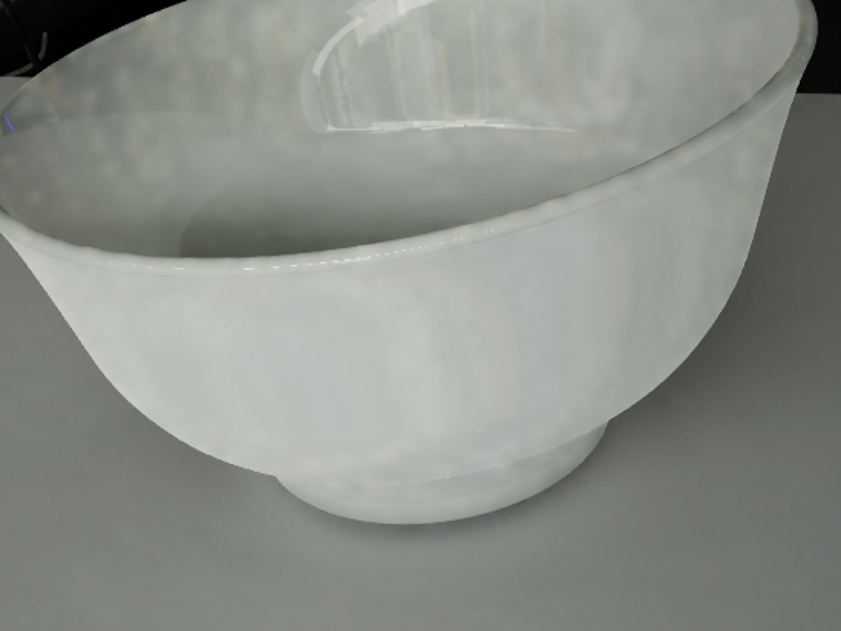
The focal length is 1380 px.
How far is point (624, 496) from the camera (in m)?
0.212
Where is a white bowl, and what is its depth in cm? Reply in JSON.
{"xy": [504, 115], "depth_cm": 26.0}
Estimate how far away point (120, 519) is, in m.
0.234
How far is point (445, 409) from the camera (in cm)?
17.5
